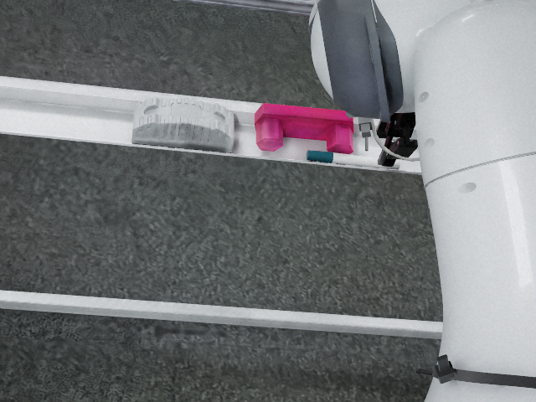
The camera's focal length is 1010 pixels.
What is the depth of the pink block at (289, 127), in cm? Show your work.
True size ≈ 14.2 cm
Edges: (254, 126), (353, 130)
Size in pixels = sqrt((353 - 254)^2 + (130 - 126)^2) = 99 px
Distance = focal length * true size / size in pixels = 1010 * 14.2 / 99 = 144.9 cm
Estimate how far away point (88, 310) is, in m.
1.761
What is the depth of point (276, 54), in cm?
273.8
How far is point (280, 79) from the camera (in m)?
2.659
